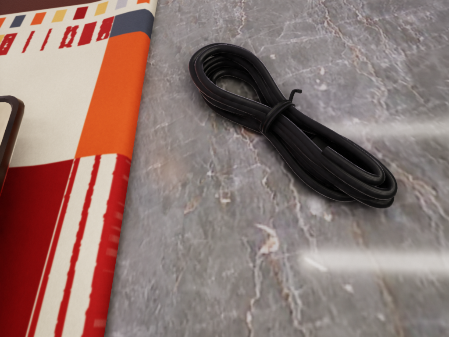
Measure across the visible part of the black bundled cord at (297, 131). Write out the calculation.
True size ≈ 11.2 cm
Endpoints: (196, 51), (391, 206)
Size in pixels = √((391 - 196)² + (206 - 51)²) = 249 px
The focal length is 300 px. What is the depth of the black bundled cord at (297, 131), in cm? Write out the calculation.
Distance from the camera = focal length × true size / size in pixels = 300 × 11.2 / 249 = 13.5 cm
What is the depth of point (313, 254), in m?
0.113
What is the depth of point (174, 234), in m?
0.124
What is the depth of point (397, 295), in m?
0.103
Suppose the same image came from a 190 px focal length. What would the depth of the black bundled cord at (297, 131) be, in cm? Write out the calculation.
Distance from the camera = focal length × true size / size in pixels = 190 × 11.2 / 249 = 8.5 cm
